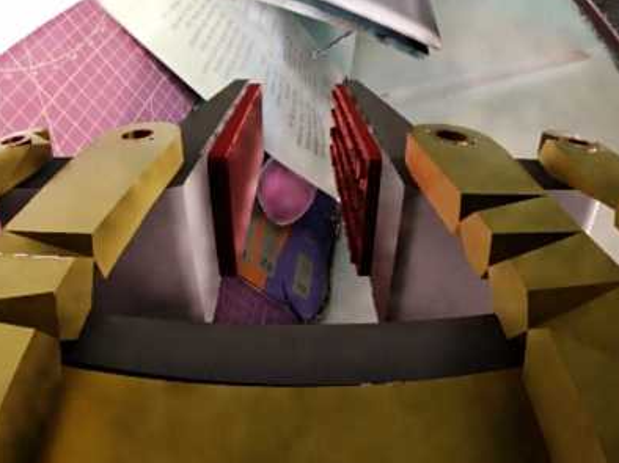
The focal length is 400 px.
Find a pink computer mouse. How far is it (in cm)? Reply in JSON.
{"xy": [278, 193], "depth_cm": 32.4}
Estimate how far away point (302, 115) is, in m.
0.372
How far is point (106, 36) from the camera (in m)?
0.226
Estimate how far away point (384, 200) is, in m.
0.055
